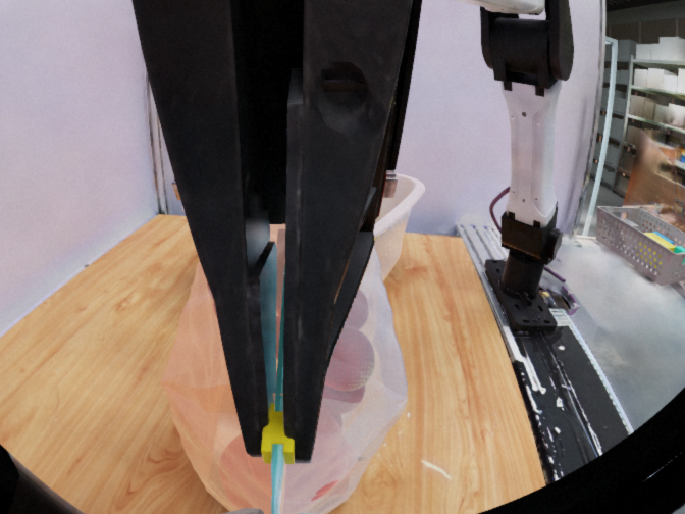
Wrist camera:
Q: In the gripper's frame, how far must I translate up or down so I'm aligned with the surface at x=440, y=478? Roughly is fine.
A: 17 centimeters down
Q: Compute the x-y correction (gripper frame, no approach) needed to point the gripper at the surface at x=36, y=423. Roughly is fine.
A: 28 centimeters left, 16 centimeters down
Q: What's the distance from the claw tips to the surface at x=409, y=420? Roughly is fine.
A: about 32 centimeters
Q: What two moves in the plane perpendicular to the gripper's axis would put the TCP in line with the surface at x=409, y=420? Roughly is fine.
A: 12 centimeters right, 14 centimeters down
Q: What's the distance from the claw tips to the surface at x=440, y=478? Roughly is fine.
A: about 28 centimeters
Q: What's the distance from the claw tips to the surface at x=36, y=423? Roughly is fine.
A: about 39 centimeters
